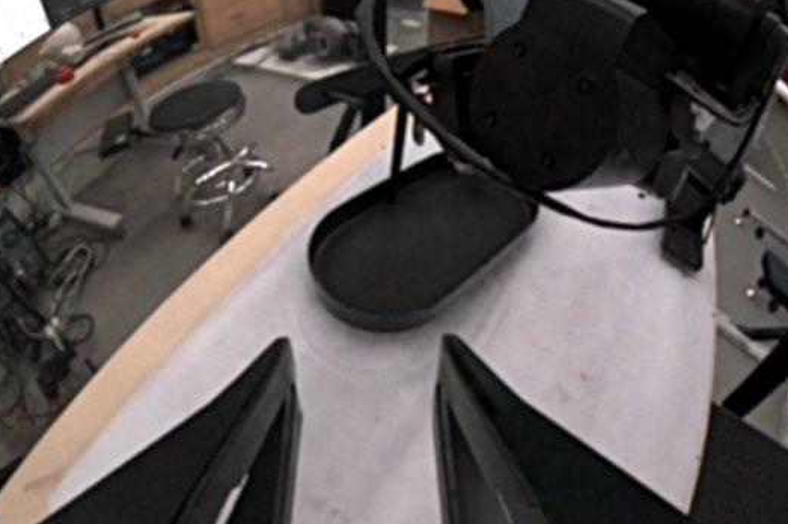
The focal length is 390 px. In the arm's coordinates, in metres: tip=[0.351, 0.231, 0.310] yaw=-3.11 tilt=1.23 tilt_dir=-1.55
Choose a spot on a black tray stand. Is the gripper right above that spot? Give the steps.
Black tray stand: pixel (419, 246)
Going straight down, the gripper lands at: (365, 478)
Error right in the image ≈ 0.061 m
Error up in the image ≈ 0.232 m
Image right, in the arm's axes = (cos(yaw), sin(yaw)) = (cos(-3.11), sin(-3.11)) = (-1.000, -0.032)
Image up, in the arm's axes = (-sin(yaw), cos(yaw)) = (0.032, -1.000)
Move = error right * image right + error up * image up = 0.061 * (-1.000, -0.032) + 0.232 * (0.032, -1.000) = (-0.054, -0.234) m
Goal = tip + move = (0.351, 0.231) + (-0.054, -0.234) = (0.297, -0.003) m
Distance to move = sqrt((-0.054)^2 + (-0.234)^2) = 0.240 m
Lined up (within 0.02 m)? 0.240 >= 0.02, so no
